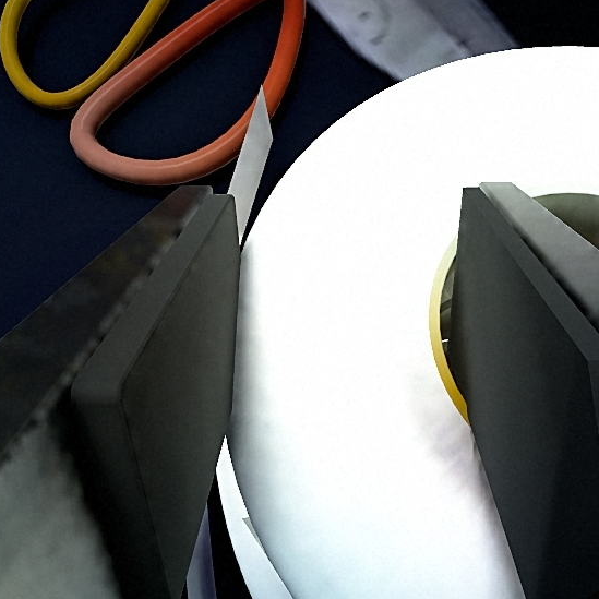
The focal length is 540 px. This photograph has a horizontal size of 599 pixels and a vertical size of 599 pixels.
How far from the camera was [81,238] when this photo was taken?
189mm

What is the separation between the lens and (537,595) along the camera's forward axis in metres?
0.041

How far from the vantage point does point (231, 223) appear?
0.067m

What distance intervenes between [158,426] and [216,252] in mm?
24

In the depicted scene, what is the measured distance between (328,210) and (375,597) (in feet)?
0.156

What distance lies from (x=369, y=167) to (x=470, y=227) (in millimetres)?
20

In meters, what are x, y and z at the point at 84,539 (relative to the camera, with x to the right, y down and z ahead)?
(-0.013, 0.015, 0.035)

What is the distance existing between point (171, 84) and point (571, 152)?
6.71 inches

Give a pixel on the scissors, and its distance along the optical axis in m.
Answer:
(108, 90), 0.199 m

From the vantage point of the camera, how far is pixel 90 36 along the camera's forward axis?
220 millimetres

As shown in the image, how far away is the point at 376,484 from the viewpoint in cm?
6.2

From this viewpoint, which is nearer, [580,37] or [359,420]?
[359,420]

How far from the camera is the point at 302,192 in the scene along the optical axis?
0.075 metres

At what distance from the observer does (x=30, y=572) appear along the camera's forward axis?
0.029 m

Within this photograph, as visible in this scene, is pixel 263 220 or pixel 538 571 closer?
pixel 538 571

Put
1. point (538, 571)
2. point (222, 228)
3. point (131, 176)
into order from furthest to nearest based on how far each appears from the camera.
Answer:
point (131, 176), point (222, 228), point (538, 571)

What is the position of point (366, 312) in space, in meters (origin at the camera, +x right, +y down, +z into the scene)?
(0.009, 0.002, 0.069)

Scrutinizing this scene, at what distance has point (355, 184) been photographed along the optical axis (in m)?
0.075
